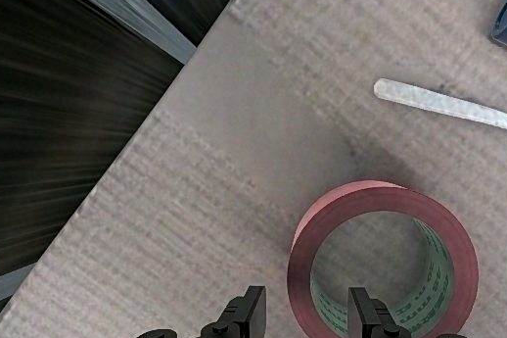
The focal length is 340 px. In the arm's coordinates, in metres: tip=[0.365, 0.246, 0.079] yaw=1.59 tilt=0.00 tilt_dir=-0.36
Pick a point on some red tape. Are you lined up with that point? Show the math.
Red tape: pixel (452, 263)
Where the gripper would land: (307, 282)
Offset right in the image ≈ 0.075 m
Offset up in the image ≈ 0.012 m
Image right, in the arm's axes = (cos(yaw), sin(yaw)) = (cos(1.59), sin(1.59)) = (-0.019, 1.000)
Image up, in the arm's axes = (-sin(yaw), cos(yaw)) = (-1.000, -0.019)
Move = offset right × image right + offset up × image up = 0.075 × (-0.019, 1.000) + 0.012 × (-1.000, -0.019) = (-0.013, 0.075) m
Target = tip + move = (0.365, 0.246) + (-0.013, 0.075) = (0.352, 0.321) m
Distance to move = √((-0.013)² + 0.075²) = 0.076 m
Lined up (within 0.02 m)? 0.076 ≥ 0.02, so no
